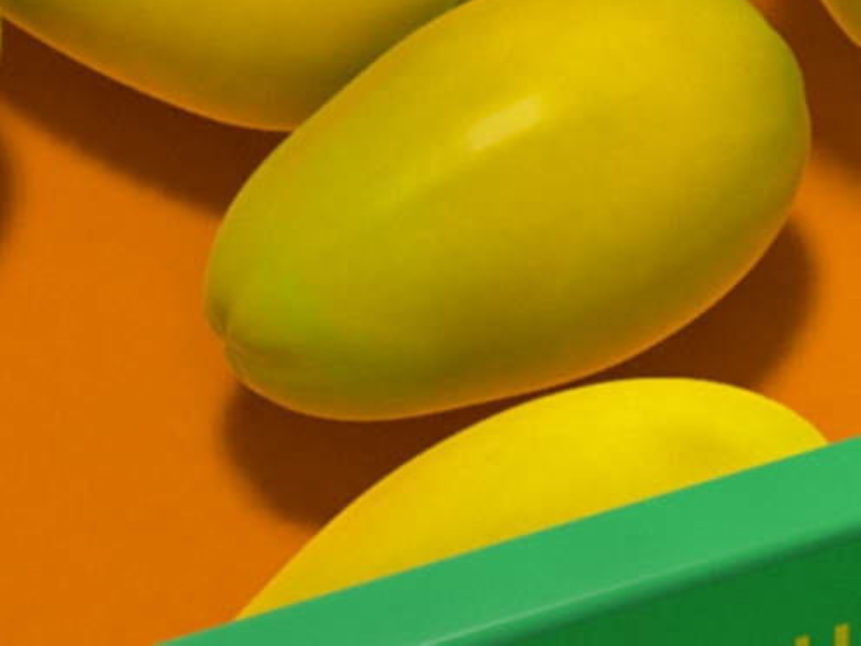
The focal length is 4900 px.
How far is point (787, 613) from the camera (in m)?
0.69
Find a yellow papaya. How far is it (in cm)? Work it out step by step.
Location: (403, 283)
Opposite edges: (220, 344), (793, 57)
Span in the image = sqrt((793 - 220)**2 + (344 - 57)**2) = 641 px
True span ~ 10.7 cm
Depth = focal length * true span / span in the image = 4900 * 10.7 / 641 = 81.8 cm
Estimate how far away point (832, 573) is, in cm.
69.3
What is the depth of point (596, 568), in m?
0.69
